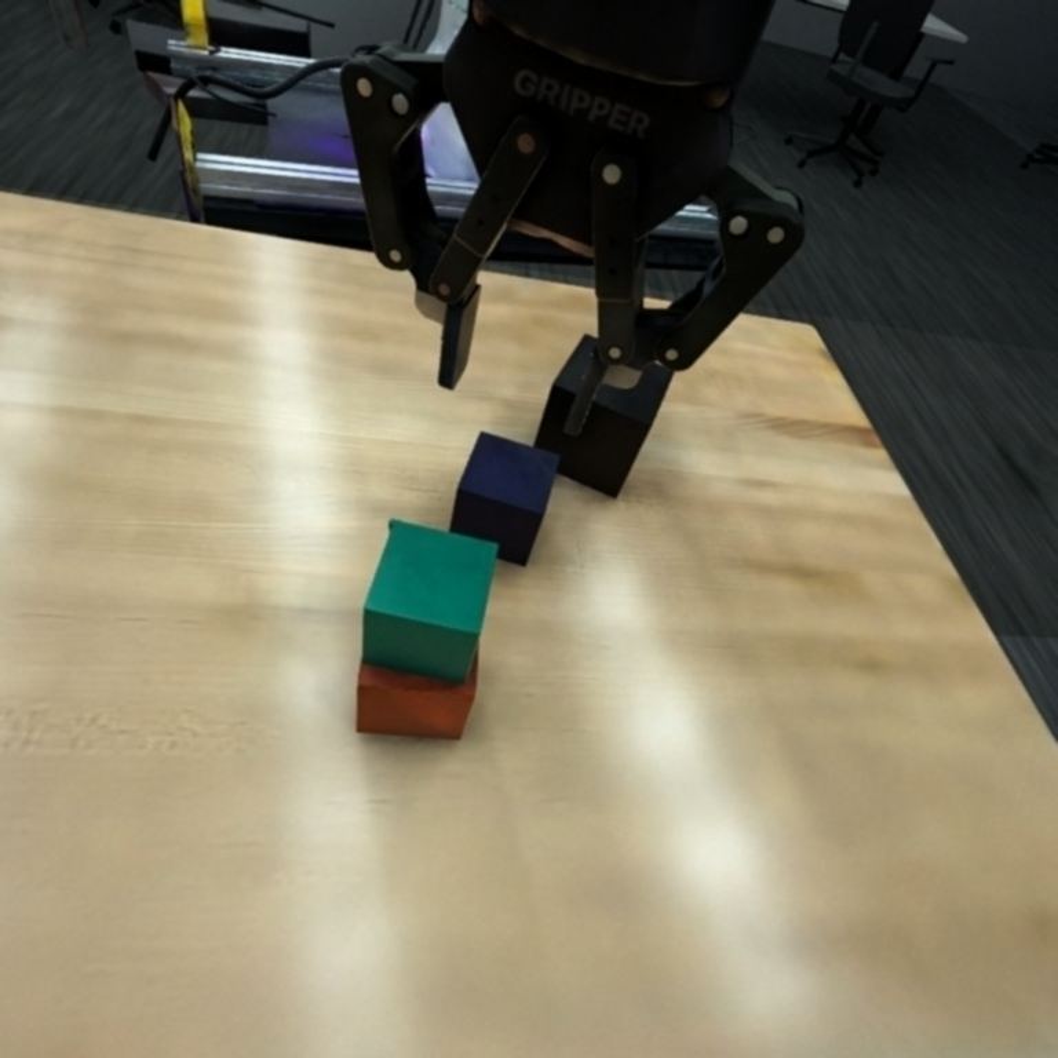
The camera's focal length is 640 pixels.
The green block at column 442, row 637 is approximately 4.4 cm in width.
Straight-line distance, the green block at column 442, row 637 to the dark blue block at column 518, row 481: 13.4 cm.
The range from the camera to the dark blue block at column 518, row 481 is 35.4 cm.
